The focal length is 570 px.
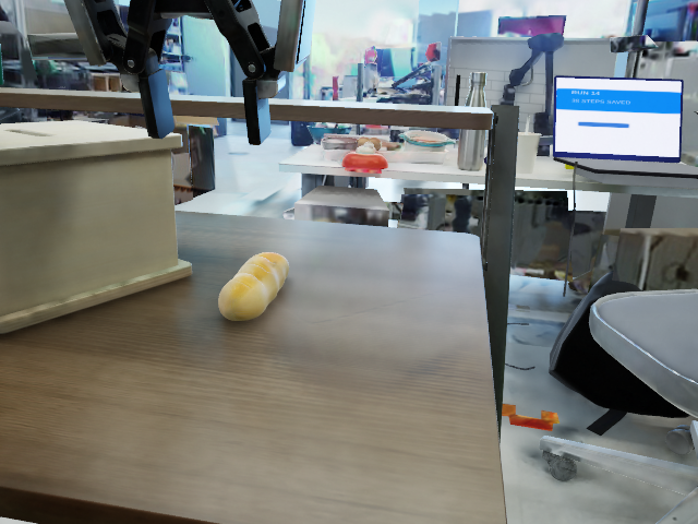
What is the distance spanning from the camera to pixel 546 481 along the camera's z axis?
1288mm

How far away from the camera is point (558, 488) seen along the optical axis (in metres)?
1.269

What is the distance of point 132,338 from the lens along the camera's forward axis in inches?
13.78

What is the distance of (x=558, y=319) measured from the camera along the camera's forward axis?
6.983ft

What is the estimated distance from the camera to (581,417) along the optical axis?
1530 millimetres

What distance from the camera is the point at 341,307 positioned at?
1.338 ft

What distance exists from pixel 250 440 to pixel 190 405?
0.142ft

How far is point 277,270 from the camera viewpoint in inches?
16.95

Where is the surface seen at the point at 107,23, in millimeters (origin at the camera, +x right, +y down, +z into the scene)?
(-141, -139, 336)

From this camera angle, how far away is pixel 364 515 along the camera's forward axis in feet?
0.709

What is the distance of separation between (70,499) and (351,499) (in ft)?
0.354

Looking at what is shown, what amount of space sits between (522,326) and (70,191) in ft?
6.195

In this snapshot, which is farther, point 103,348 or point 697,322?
point 697,322

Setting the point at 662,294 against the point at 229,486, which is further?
the point at 662,294

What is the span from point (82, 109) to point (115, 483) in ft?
1.587

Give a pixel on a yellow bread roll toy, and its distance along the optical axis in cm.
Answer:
(252, 278), 38.9 cm

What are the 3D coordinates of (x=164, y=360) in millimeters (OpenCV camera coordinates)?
(-105, 56, 325)

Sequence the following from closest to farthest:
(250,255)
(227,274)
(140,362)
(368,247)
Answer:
1. (140,362)
2. (227,274)
3. (250,255)
4. (368,247)
